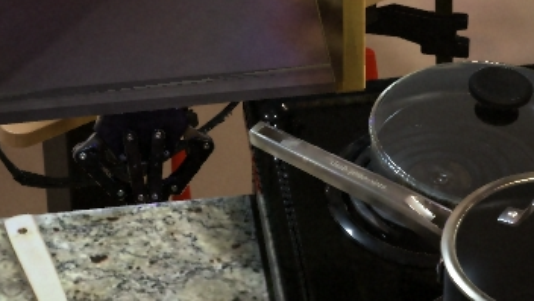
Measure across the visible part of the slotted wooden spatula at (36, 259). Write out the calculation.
Actual size: about 2.8 cm
Opposite edges: (19, 266), (49, 254)
Size in pixels = sqrt((49 - 19)^2 + (266 - 254)^2) = 32 px
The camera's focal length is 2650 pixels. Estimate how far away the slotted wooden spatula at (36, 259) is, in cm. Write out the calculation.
Depth = focal length * actual size / size in pixels = 2650 * 2.8 / 32 = 231.9 cm
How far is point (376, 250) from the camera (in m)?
2.14
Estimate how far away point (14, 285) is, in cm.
220.5
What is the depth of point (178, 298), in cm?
218.6
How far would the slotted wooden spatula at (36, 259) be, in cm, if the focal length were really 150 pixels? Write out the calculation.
Depth = focal length * actual size / size in pixels = 150 * 2.8 / 32 = 13.1 cm
